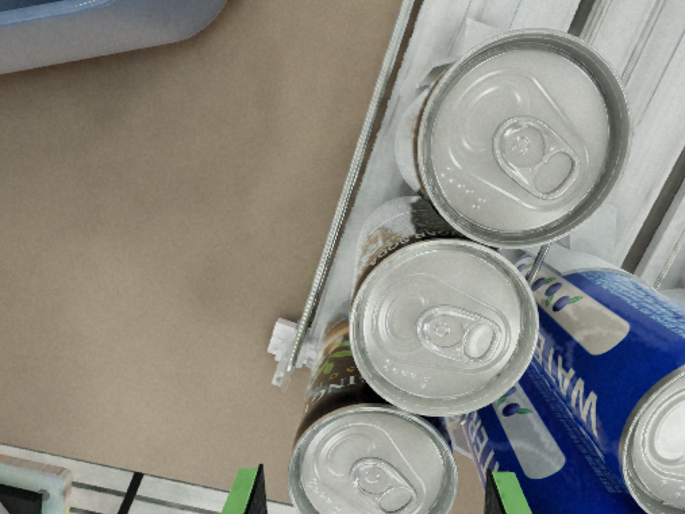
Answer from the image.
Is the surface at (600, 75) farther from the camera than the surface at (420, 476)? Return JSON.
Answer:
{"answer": false}
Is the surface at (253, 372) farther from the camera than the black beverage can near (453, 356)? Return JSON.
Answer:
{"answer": true}
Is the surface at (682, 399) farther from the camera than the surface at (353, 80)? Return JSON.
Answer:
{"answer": false}
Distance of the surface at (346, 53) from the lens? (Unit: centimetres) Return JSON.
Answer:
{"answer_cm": 24.2}
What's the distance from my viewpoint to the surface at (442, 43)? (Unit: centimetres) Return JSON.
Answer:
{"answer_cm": 22.9}
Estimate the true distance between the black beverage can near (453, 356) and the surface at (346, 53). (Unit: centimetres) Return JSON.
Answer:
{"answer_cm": 16.4}
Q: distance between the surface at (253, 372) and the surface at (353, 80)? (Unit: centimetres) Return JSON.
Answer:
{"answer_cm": 16.3}
